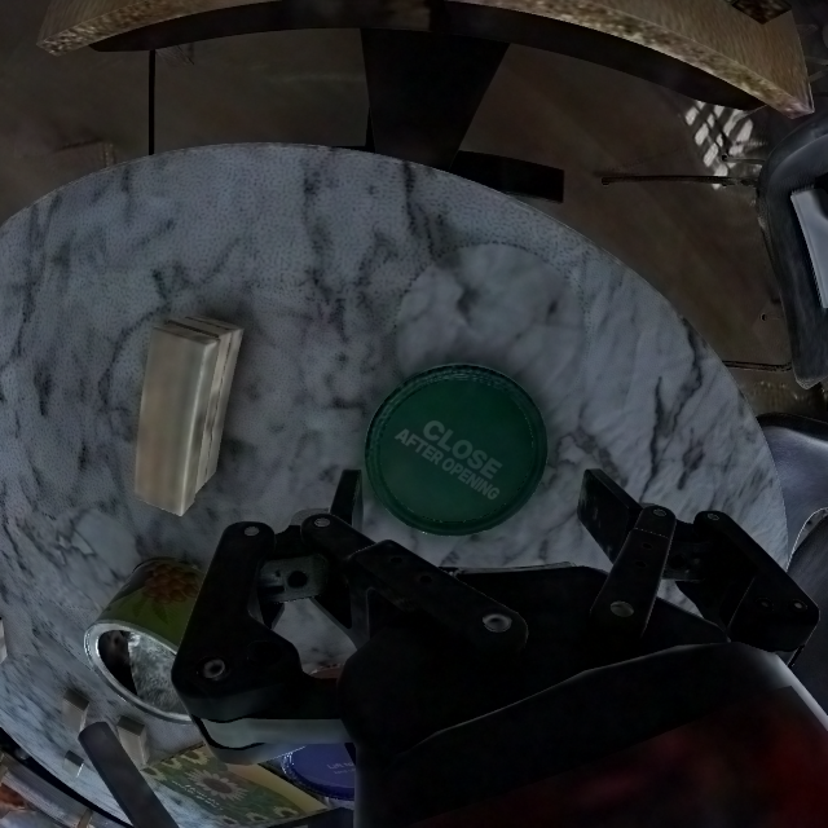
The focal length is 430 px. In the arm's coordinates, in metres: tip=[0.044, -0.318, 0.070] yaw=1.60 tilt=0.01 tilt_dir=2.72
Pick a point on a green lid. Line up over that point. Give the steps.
Green lid: pixel (439, 466)
Going straight down, the gripper lands at: (459, 451)
Error right in the image ≈ -0.008 m
Error up in the image ≈ -0.008 m
Image right, in the arm's axes = (cos(yaw), sin(yaw)) = (cos(1.60), sin(1.60)) = (-0.029, 1.000)
Image up, in the arm's axes = (-sin(yaw), cos(yaw)) = (-1.000, -0.029)
Move = error right × image right + error up × image up = -0.008 × (-0.029, 1.000) + (-0.008) × (-1.000, -0.029) = (0.008, -0.008) m
Target = tip + move = (0.044, -0.318) + (0.008, -0.008) = (0.052, -0.326) m
Length of the move = √(0.008² + (-0.008)²) = 0.011 m
Lined up before moving (within 0.02 m)? 0.011 < 0.02, so yes
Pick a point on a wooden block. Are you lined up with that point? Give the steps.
Wooden block: pixel (229, 373)
Going straight down, the gripper lands at: (459, 451)
Error right in the image ≈ -0.106 m
Error up in the image ≈ 0.036 m
Image right, in the arm's axes = (cos(yaw), sin(yaw)) = (cos(1.60), sin(1.60)) = (-0.029, 1.000)
Image up, in the arm's axes = (-sin(yaw), cos(yaw)) = (-1.000, -0.029)
Move = error right × image right + error up × image up = -0.106 × (-0.029, 1.000) + 0.036 × (-1.000, -0.029) = (-0.033, -0.107) m
Target = tip + move = (0.044, -0.318) + (-0.033, -0.107) = (0.011, -0.425) m
Length of the move = √((-0.033)² + (-0.107)²) = 0.112 m
Lined up (within 0.02 m)? 0.112 ≥ 0.02, so no
